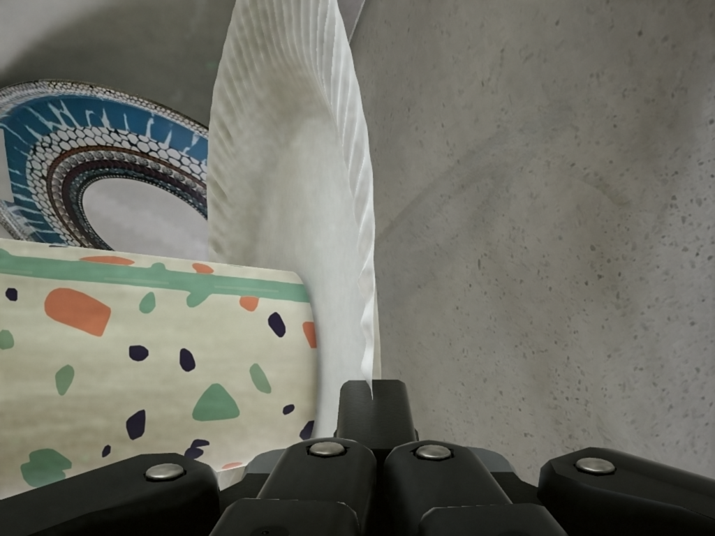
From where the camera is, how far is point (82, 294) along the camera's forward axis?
0.192 meters

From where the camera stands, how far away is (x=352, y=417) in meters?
0.110

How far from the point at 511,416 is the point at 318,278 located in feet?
1.037

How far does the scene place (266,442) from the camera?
213 millimetres

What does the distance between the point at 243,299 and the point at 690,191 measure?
0.760ft

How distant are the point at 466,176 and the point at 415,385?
0.197 meters

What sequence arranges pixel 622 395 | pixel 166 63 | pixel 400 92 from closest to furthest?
pixel 622 395, pixel 400 92, pixel 166 63

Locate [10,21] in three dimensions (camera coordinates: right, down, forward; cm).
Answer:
(-31.3, -22.3, 66.2)

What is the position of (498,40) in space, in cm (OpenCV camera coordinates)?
(9.4, -15.2, 48.7)

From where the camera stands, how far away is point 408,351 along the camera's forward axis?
2.112ft

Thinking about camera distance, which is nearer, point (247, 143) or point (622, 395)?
point (247, 143)

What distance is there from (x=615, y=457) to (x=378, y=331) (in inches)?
3.13

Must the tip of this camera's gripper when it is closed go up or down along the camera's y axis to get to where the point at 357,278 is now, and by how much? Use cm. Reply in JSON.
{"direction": "up", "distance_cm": 2.8}

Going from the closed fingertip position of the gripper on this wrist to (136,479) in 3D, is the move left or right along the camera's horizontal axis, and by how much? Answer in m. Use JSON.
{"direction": "left", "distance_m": 0.027}

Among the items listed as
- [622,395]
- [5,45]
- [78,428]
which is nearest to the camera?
[78,428]

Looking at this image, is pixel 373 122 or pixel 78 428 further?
pixel 373 122

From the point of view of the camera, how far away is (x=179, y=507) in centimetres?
7.6

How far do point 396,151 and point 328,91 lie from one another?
48.5cm

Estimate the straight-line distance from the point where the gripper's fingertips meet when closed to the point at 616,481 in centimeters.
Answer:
6.1

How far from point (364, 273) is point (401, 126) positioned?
52.5cm

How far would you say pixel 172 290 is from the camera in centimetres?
20.4

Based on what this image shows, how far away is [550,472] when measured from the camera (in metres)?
0.082

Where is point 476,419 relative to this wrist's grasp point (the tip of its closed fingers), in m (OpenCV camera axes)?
(0.085, 0.080, 0.402)

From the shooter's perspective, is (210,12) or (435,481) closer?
(435,481)

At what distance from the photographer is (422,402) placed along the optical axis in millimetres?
621

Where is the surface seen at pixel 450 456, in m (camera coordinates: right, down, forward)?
(0.011, 0.022, 0.087)

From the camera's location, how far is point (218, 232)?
31.0 cm
